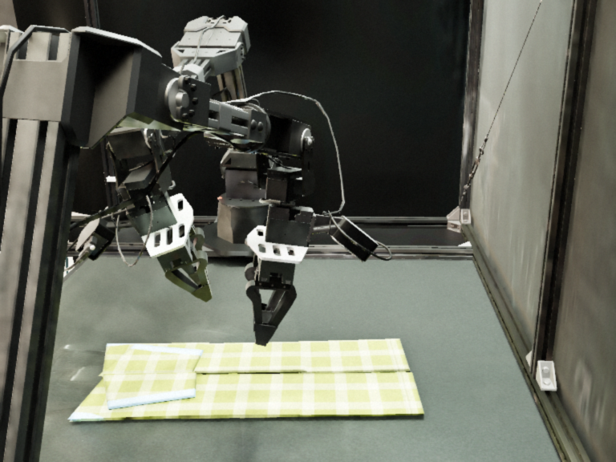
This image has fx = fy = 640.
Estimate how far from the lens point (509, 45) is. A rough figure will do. It's about 102 centimetres away.
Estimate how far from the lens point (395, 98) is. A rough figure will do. It's about 129 centimetres away.
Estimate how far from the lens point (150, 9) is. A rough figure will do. It's about 127 centimetres away.
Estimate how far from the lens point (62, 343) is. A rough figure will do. It's about 93 centimetres away.
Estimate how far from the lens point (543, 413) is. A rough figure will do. It's about 74 centimetres away.
